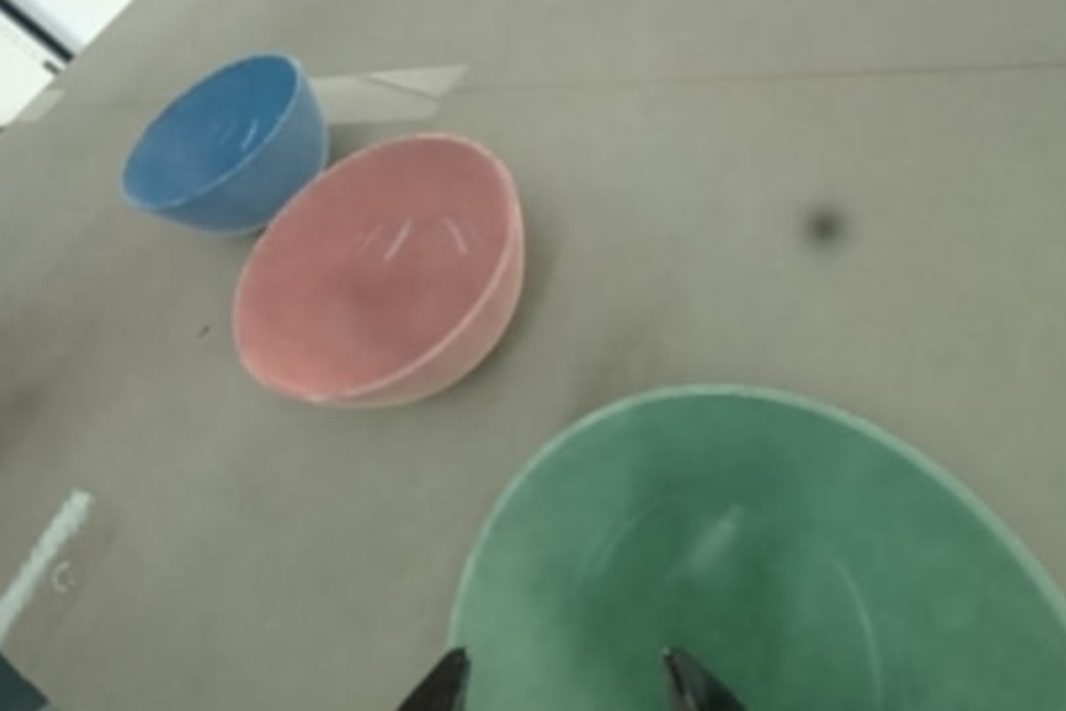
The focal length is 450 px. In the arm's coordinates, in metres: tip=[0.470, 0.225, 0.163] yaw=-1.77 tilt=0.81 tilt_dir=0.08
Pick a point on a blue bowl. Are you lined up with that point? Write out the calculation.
Blue bowl: at (244, 126)
Going straight down, the gripper lands at: (612, 627)
Gap right in the image ≈ -0.253 m
Gap up in the image ≈ 0.317 m
Image right, in the arm's axes = (cos(yaw), sin(yaw)) = (cos(-1.77), sin(-1.77)) = (-0.198, -0.980)
Image up, in the arm's axes = (-sin(yaw), cos(yaw)) = (0.980, -0.198)
Move = gap right × image right + gap up × image up = -0.253 × (-0.198, -0.980) + 0.317 × (0.980, -0.198) = (0.361, 0.185) m
New position = tip + move = (0.470, 0.225) + (0.361, 0.185) = (0.831, 0.410) m
Length of the move = √(0.361² + 0.185²) = 0.406 m
Lined up (within 0.02 m)? 0.406 ≥ 0.02, so no
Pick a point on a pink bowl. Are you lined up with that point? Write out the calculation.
Pink bowl: at (356, 276)
Going straight down, the gripper lands at: (612, 627)
Gap right in the image ≈ -0.129 m
Gap up in the image ≈ 0.162 m
Image right, in the arm's axes = (cos(yaw), sin(yaw)) = (cos(-1.77), sin(-1.77)) = (-0.198, -0.980)
Image up, in the arm's axes = (-sin(yaw), cos(yaw)) = (0.980, -0.198)
Move = gap right × image right + gap up × image up = -0.129 × (-0.198, -0.980) + 0.162 × (0.980, -0.198) = (0.184, 0.094) m
New position = tip + move = (0.470, 0.225) + (0.184, 0.094) = (0.654, 0.319) m
Length of the move = √(0.184² + 0.094²) = 0.207 m
Lined up (within 0.02 m)? 0.207 ≥ 0.02, so no
